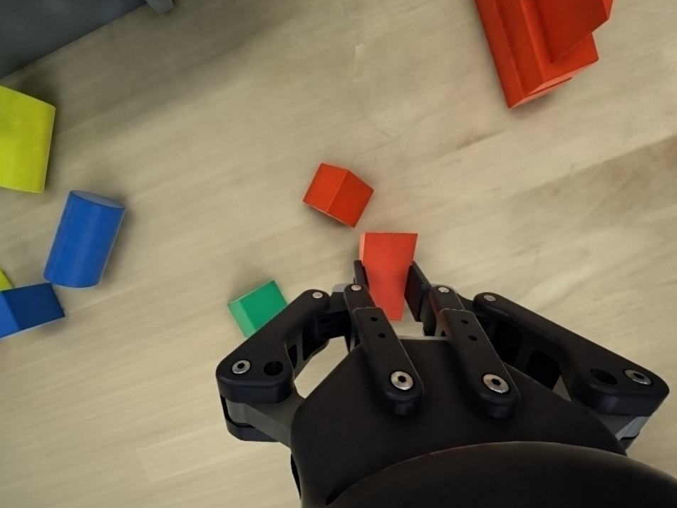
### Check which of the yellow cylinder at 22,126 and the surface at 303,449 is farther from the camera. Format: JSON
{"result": "yellow cylinder at 22,126"}

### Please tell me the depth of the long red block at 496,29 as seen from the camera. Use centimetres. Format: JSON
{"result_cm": 15.9}

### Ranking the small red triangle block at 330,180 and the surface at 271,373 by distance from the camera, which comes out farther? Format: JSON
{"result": "small red triangle block at 330,180"}

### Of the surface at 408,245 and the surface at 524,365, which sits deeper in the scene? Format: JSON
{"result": "surface at 408,245"}

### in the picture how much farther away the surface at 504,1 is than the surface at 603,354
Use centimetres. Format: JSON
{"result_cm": 6.2}

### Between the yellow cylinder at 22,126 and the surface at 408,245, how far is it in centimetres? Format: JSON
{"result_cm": 25.3}

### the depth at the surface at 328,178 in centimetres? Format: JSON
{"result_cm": 16.8}

